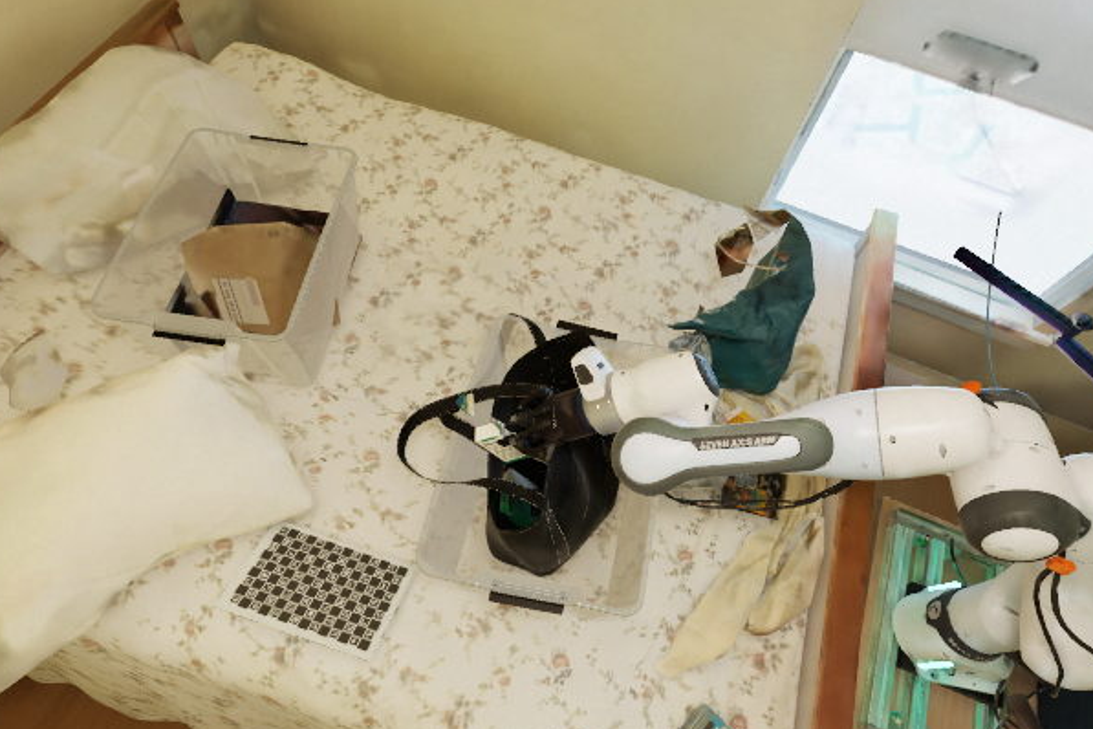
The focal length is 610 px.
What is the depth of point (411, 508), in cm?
130.8
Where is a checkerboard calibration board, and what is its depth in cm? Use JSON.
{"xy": [310, 588], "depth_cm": 117.8}
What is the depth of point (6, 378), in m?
1.15
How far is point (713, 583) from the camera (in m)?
1.26
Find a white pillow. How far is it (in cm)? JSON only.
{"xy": [90, 508], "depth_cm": 106.3}
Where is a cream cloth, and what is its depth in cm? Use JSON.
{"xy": [789, 587], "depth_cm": 124.9}
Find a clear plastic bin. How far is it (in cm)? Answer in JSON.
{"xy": [297, 167], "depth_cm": 142.2}
